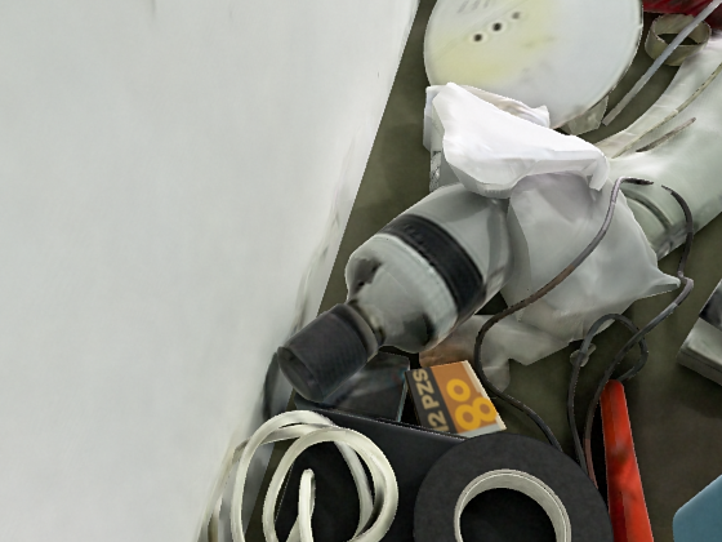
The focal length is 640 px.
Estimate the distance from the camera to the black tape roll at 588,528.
262 mm
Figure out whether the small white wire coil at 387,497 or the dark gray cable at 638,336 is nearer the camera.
the small white wire coil
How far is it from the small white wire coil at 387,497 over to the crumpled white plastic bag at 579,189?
211 mm
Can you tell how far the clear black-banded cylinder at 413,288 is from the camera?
337 mm
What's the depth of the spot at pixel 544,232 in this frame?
349 mm
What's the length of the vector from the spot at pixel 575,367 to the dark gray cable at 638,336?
38 mm
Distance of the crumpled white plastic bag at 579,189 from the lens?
373 mm
